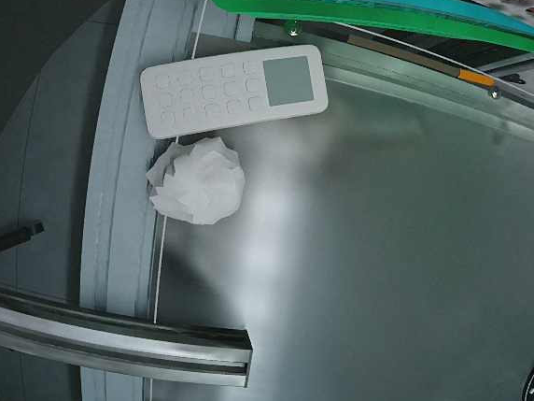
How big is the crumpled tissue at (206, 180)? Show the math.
Physical span ≈ 5.5 cm
Endpoints: (151, 188), (244, 176)
Span in pixels = √((244 − 151)² + (188 − 176)²) = 94 px
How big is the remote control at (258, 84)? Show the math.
Physical span ≈ 11.0 cm
Endpoints: (143, 104), (323, 74)
Span in pixels = √((323 − 143)² + (104 − 74)²) = 182 px
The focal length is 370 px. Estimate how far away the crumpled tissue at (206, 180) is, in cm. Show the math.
Distance = focal length × physical span / span in pixels = 370 × 5.5 / 94 = 21.6 cm
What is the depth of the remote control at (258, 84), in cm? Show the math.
Distance = focal length × physical span / span in pixels = 370 × 11.0 / 182 = 22.4 cm
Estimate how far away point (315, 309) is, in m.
0.255
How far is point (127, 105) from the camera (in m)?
0.230
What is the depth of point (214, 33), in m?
0.231
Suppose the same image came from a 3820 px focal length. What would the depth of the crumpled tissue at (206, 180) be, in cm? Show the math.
Distance = focal length × physical span / span in pixels = 3820 × 5.5 / 94 = 223.5 cm
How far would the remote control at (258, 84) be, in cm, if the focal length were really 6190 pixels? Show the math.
Distance = focal length × physical span / span in pixels = 6190 × 11.0 / 182 = 374.1 cm
